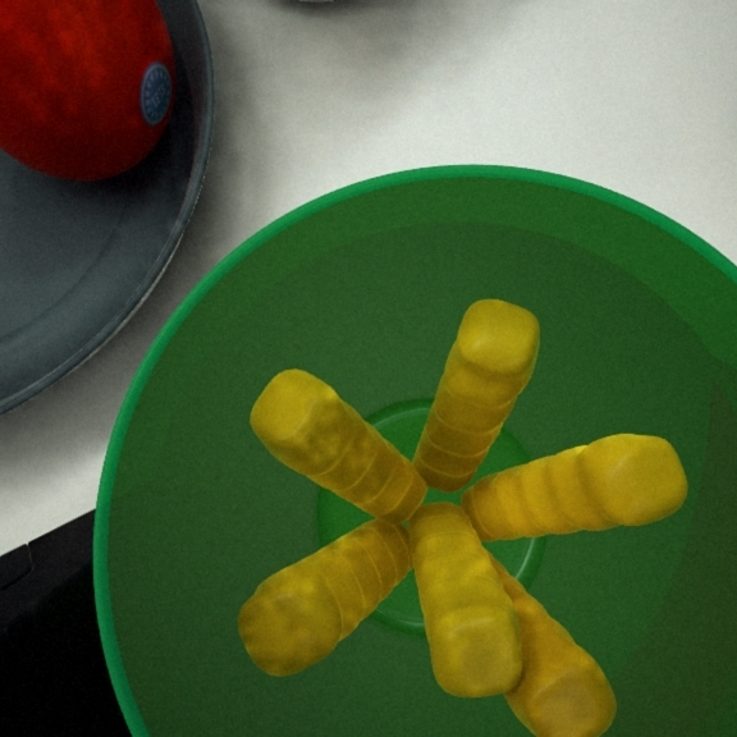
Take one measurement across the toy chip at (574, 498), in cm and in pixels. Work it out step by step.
Real size ≈ 1.4 cm
Edge pixels: (568, 449), (578, 530)
Apparent size = sqrt((578 - 568)^2 + (530 - 449)^2) = 82 px
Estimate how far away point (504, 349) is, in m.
0.095
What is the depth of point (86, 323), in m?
0.256
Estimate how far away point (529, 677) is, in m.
0.088
